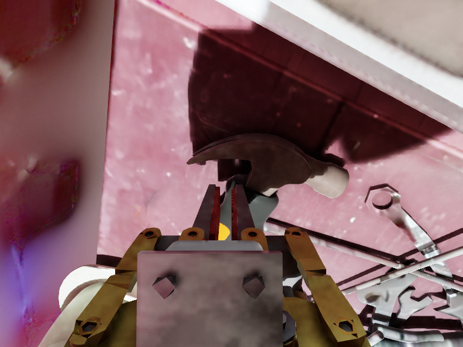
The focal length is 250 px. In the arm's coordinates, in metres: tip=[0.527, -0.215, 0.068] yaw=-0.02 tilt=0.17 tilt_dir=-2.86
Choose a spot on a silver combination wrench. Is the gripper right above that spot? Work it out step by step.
Silver combination wrench: at (410, 227)
Spot straight below the gripper: (228, 192)
Offset right in the picture ≈ 0.140 m
Offset up in the picture ≈ -0.029 m
Picture right, in the arm's axes = (cos(yaw), sin(yaw)) = (cos(-0.02), sin(-0.02)) = (1.000, -0.020)
Picture up, in the arm's axes = (-sin(yaw), cos(yaw)) = (0.020, 1.000)
Move = offset right × picture right + offset up × picture up = 0.140 × (1.000, -0.020) + (-0.029) × (0.020, 1.000) = (0.139, -0.032) m
Target = tip + move = (0.527, -0.215) + (0.139, -0.032) = (0.666, -0.247) m
Length of the move = √(0.139² + (-0.032)²) = 0.143 m
Lined up (within 0.02 m)? 0.143 ≥ 0.02, so no
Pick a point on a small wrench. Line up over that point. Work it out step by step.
Small wrench: at (408, 306)
Spot straight below the gripper: (228, 192)
Offset right in the picture ≈ 0.161 m
Offset up in the picture ≈ -0.116 m
Picture right, in the arm's axes = (cos(yaw), sin(yaw)) = (cos(-0.02), sin(-0.02)) = (1.000, -0.020)
Picture up, in the arm's axes = (-sin(yaw), cos(yaw)) = (0.020, 1.000)
Move = offset right × picture right + offset up × picture up = 0.161 × (1.000, -0.020) + (-0.116) × (0.020, 1.000) = (0.159, -0.119) m
Target = tip + move = (0.527, -0.215) + (0.159, -0.119) = (0.686, -0.334) m
Length of the move = √(0.159² + (-0.119)²) = 0.199 m
Already lined up (within 0.02 m)? 0.199 ≥ 0.02, so no
